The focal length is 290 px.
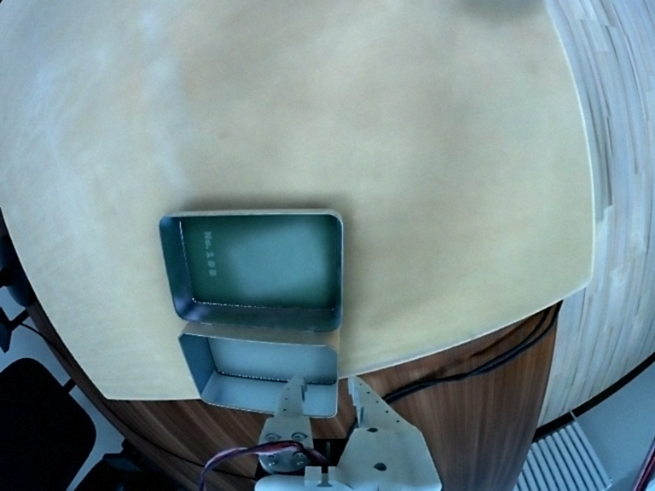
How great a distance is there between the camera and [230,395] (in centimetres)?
20.3

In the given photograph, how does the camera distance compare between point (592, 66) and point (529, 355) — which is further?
point (592, 66)

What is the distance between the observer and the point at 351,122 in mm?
154

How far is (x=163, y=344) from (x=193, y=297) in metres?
0.079

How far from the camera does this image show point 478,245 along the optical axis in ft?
0.574

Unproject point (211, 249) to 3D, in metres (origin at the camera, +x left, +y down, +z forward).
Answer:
(0.079, 0.003, 0.184)

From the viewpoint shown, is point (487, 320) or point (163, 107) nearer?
point (163, 107)

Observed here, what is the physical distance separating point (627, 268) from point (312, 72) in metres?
1.866

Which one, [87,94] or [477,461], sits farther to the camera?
[477,461]

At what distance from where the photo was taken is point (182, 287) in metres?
0.186

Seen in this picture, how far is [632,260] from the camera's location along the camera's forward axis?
93.0 cm

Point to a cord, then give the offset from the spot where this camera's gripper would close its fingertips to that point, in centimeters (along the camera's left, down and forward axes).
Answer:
(489, 363), offset (-14.6, 2.1, 4.2)

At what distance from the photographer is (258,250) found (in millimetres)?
182

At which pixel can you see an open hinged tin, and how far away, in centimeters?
[292,291], 18.9 centimeters

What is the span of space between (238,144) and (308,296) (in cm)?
10.8

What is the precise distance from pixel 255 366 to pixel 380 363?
0.104 meters

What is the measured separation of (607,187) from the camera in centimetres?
82.9

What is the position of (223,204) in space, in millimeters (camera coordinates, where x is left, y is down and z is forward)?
(68, -27, 175)

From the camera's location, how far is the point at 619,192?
0.826 m
